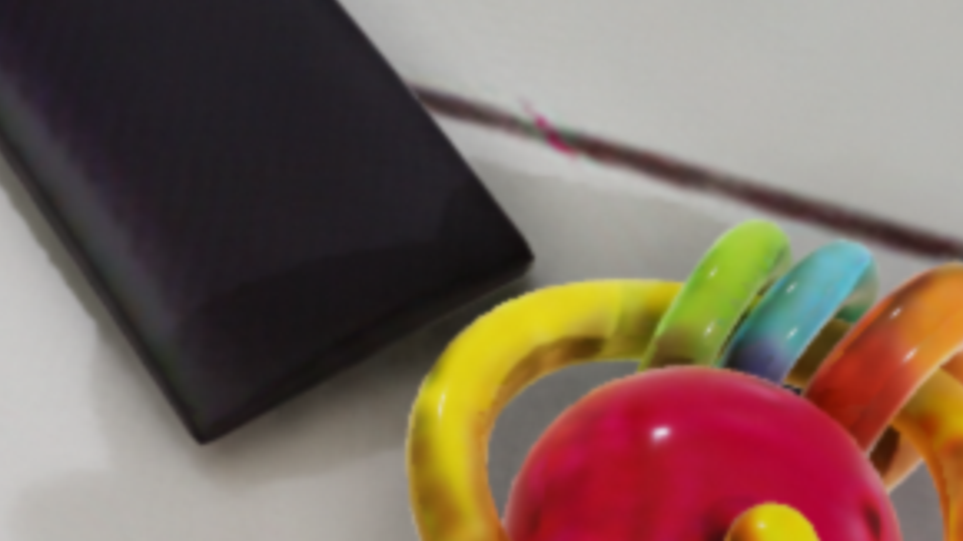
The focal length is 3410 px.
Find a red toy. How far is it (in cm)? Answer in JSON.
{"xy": [768, 429], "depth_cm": 28.9}
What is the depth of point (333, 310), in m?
0.324
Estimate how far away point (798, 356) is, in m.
0.308
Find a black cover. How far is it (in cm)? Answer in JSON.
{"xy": [303, 240], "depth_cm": 32.8}
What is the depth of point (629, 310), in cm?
31.2
